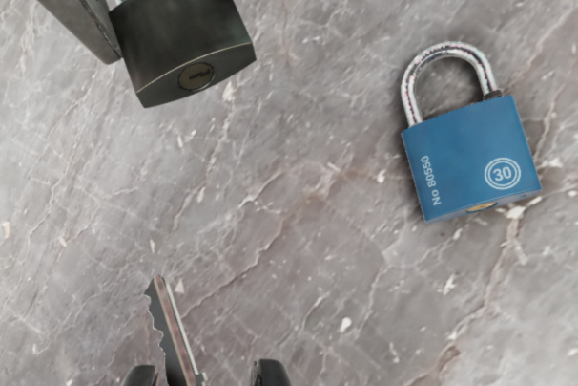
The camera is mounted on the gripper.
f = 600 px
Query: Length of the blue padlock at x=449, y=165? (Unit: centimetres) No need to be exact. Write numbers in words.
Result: Six centimetres.
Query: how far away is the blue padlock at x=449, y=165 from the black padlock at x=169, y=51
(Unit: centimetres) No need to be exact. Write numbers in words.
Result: Eleven centimetres.
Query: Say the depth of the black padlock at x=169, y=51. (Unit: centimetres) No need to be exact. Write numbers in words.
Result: Fifteen centimetres.
